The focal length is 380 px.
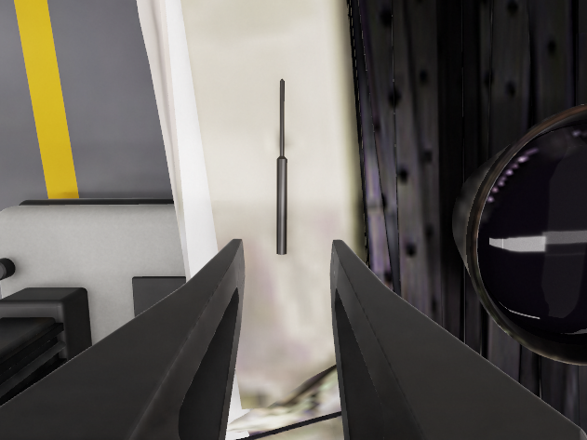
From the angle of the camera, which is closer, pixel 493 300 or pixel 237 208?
pixel 493 300

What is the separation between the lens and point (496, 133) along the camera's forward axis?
0.399ft

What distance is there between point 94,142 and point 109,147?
0.120 feet

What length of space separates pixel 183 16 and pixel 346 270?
0.10 meters

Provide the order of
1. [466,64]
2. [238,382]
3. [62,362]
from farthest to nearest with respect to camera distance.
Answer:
[62,362] > [238,382] > [466,64]

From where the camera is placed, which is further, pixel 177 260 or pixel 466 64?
pixel 177 260

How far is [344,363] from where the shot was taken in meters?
0.10

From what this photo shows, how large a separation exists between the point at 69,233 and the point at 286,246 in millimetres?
744

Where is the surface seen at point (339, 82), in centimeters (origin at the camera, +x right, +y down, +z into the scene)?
(1.5, -4.7, 12.8)

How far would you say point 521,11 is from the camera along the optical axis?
117mm

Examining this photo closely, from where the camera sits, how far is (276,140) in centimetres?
13.1

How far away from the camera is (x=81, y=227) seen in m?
0.74

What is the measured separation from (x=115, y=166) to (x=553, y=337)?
37.84 inches

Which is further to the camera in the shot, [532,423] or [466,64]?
[466,64]

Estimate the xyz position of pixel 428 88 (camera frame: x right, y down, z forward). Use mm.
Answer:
(41, -40, 116)

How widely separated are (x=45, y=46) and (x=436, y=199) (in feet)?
3.44

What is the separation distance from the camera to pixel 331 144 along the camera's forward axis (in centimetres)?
13.1

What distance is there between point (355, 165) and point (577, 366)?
107 mm

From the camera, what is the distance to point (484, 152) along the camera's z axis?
0.12m

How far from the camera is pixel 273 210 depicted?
0.13 meters

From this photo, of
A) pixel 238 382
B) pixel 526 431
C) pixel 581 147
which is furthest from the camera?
pixel 238 382

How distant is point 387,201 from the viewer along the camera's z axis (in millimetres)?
123

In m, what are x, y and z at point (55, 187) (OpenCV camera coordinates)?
(-0.578, -0.079, 0.917)
